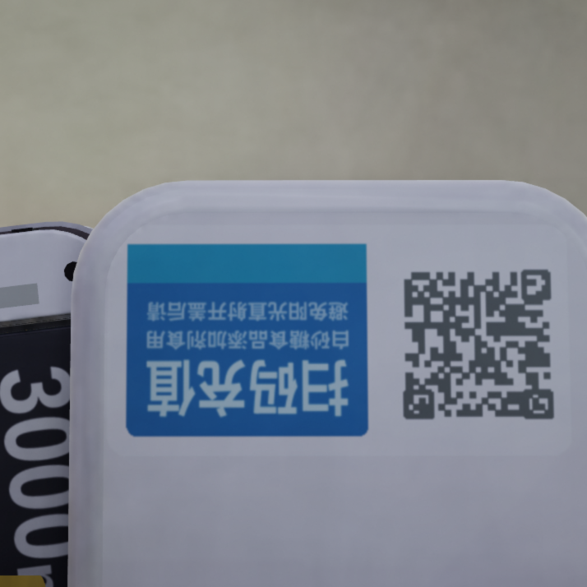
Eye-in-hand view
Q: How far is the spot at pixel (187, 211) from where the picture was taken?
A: About 8.7cm.
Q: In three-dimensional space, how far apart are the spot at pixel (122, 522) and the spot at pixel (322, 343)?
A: About 2.8cm.
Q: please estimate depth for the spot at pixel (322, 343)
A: About 8.6cm.
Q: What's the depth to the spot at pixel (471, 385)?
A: About 8.6cm.
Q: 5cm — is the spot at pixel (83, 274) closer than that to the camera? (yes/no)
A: No.
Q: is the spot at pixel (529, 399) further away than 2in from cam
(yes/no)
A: Yes.
